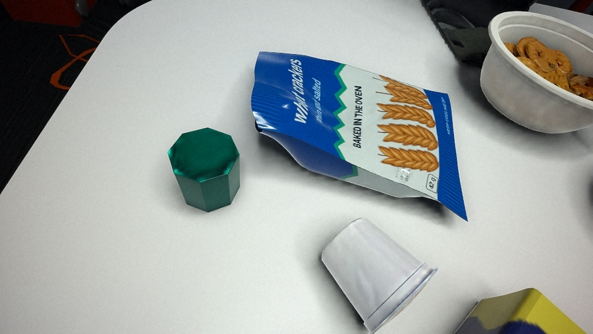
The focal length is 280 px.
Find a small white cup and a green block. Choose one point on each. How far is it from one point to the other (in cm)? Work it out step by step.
Small white cup: at (361, 258), depth ≈ 14.1 cm
Green block: at (212, 182), depth ≈ 15.5 cm
Offset across the image ≈ 8.8 cm
Depth offset = 15.5 − 14.1 = 1.4 cm
Straight-line distance = √(offset across the image² + depth offset²) = √(8.8² + 1.4²) = 8.9 cm
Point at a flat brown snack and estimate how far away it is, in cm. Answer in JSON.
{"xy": [522, 43], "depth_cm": 29.8}
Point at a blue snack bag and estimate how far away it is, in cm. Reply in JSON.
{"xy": [358, 116], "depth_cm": 21.7}
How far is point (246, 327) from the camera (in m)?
0.150
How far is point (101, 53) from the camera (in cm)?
25.3
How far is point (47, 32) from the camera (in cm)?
134.3
